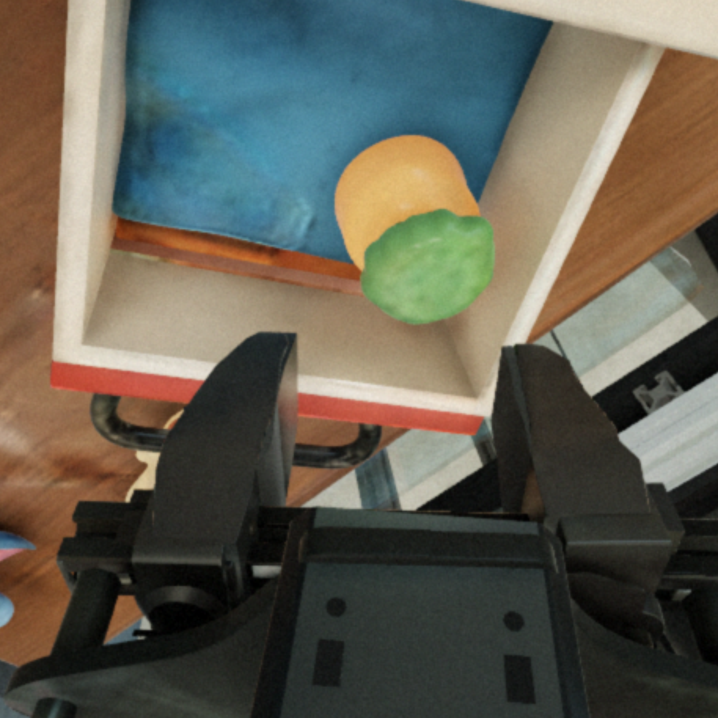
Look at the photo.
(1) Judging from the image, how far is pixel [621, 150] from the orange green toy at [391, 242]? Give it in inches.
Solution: 4.9
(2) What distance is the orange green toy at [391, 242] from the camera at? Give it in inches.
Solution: 6.4
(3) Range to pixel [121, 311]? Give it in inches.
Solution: 7.0
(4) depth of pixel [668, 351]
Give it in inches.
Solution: 13.6
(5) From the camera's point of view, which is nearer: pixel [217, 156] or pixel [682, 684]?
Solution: pixel [682, 684]
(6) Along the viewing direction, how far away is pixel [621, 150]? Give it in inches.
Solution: 9.6
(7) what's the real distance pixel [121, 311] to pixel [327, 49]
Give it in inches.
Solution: 3.2
